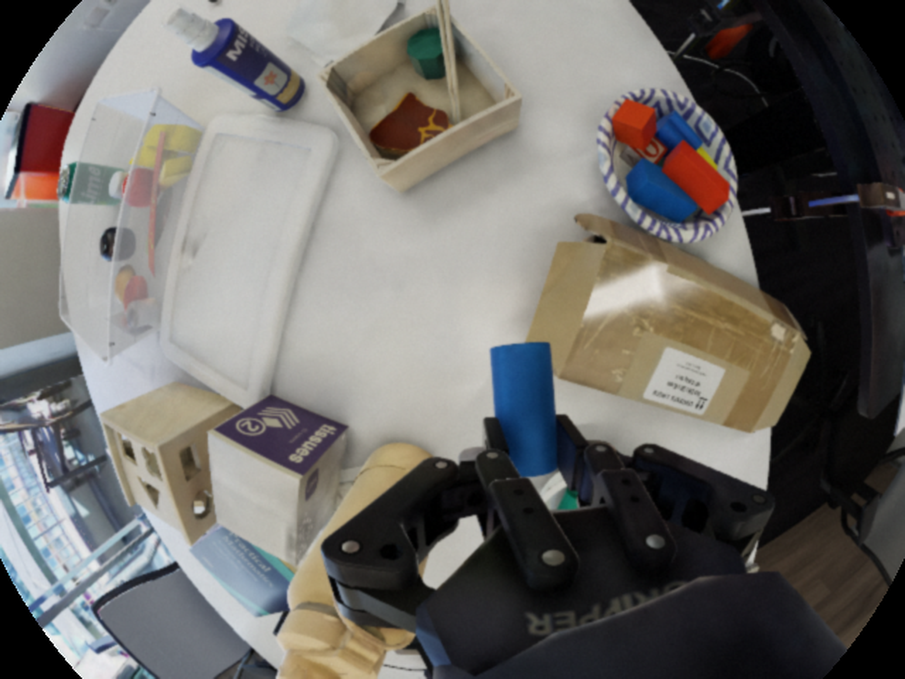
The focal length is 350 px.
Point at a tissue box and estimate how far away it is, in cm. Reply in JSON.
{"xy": [290, 461], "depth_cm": 26.9}
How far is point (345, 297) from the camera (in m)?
0.334
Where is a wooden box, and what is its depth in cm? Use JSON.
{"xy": [386, 61], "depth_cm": 25.8}
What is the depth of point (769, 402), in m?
0.250
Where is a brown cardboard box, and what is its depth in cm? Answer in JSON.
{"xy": [689, 360], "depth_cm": 25.1}
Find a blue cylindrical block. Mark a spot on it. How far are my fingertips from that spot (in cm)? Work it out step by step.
Where the fingertips would meet: pixel (525, 433), depth ≈ 16.4 cm
Blue cylindrical block: pixel (521, 413), depth ≈ 14.9 cm
Forward = object depth − fingertip depth = 14.9 − 16.4 = -1.5 cm
Right of the fingertips ≈ -0.6 cm
Down from the fingertips ≈ -1.3 cm
Distance = √(forward² + right² + down²) = √((-1.5)² + (-0.6)² + (-1.3)²) = 2.1 cm
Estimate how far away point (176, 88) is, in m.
0.303
